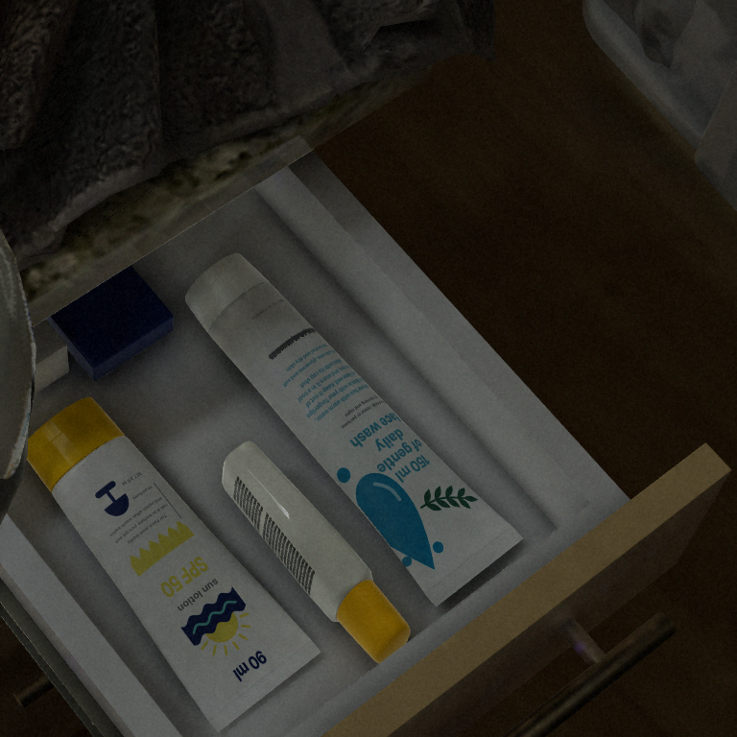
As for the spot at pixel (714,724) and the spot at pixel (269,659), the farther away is the spot at pixel (714,724).
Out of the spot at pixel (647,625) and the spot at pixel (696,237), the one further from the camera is the spot at pixel (696,237).
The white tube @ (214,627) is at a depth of 0.955 m.
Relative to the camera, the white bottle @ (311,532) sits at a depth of 0.951 m.
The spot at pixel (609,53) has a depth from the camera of 2.000 m.
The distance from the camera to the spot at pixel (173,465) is 1.005 m.
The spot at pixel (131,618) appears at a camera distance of 0.969 m.
